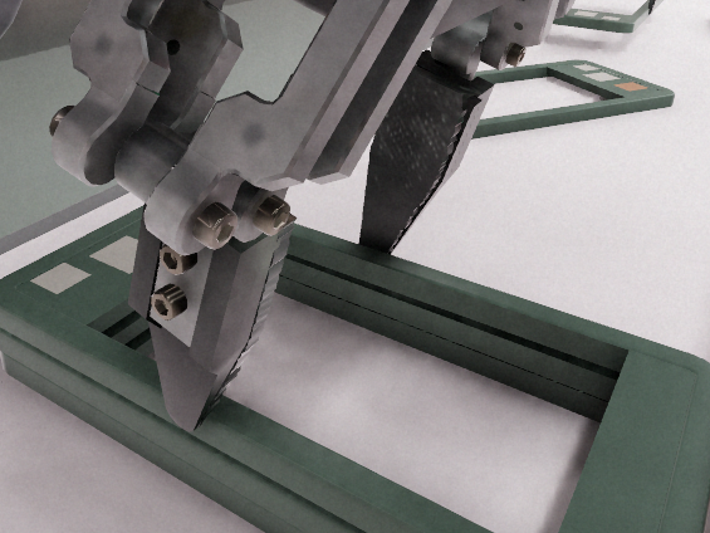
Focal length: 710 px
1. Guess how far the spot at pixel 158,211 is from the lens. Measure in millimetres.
81 mm
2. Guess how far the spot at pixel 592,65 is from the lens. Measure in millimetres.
438 mm
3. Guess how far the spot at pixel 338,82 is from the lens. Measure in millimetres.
77 mm
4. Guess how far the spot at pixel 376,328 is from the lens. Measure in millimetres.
209 mm
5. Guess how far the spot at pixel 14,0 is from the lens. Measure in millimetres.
247 mm
